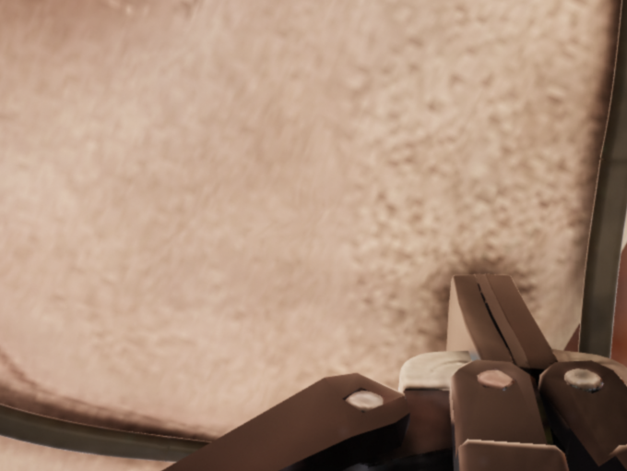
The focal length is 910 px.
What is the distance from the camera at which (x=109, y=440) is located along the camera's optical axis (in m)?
0.175

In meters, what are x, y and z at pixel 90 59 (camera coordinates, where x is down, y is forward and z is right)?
(-0.029, 0.148, -0.036)

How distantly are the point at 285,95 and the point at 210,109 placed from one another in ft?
0.042

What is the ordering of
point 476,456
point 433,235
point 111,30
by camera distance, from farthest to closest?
point 433,235 → point 111,30 → point 476,456

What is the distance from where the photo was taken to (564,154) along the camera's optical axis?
161mm

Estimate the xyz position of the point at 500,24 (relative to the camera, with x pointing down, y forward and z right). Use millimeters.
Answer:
(-35, 152, 31)

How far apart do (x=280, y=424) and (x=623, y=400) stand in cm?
4.5

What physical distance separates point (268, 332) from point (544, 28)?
7.3 cm

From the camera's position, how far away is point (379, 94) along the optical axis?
0.506 ft

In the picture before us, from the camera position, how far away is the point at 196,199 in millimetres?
159

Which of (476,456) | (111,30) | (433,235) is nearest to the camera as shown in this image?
(476,456)

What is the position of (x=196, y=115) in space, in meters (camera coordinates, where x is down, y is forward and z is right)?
(-0.020, 0.154, -0.020)

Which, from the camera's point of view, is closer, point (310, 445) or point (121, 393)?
point (310, 445)

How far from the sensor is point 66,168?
15.5cm

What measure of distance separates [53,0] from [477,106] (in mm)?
72

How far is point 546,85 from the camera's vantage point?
0.156m

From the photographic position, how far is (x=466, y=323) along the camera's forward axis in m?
0.148

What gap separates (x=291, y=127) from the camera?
0.155 m

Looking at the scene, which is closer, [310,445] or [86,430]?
[310,445]

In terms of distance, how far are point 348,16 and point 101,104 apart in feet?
0.142

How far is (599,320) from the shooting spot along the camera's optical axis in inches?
6.46
